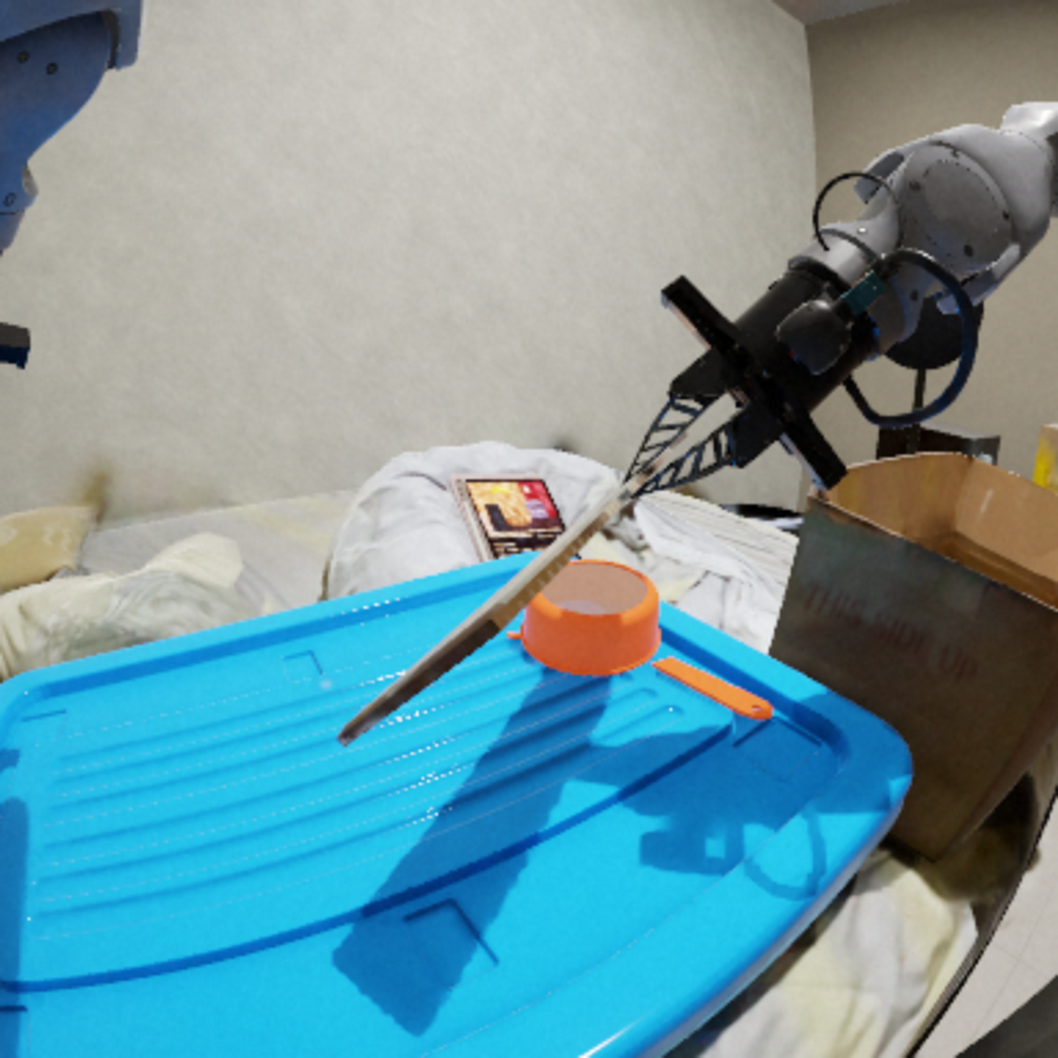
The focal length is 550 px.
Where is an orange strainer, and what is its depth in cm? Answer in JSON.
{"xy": [610, 626], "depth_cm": 43.3}
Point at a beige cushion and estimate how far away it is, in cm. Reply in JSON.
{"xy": [31, 544], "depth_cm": 77.5}
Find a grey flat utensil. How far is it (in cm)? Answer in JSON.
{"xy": [450, 648], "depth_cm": 14.0}
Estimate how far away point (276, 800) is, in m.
0.291
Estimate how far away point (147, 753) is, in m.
0.304
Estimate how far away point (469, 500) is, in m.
0.858
